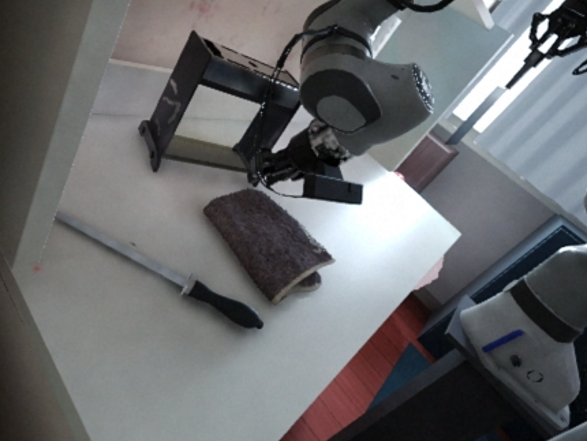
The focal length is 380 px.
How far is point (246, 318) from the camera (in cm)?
46.2
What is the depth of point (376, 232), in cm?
89.2
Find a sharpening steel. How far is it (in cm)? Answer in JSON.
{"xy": [219, 303], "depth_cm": 46.3}
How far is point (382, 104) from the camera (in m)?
0.49
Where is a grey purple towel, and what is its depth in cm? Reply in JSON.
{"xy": [298, 260], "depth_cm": 57.0}
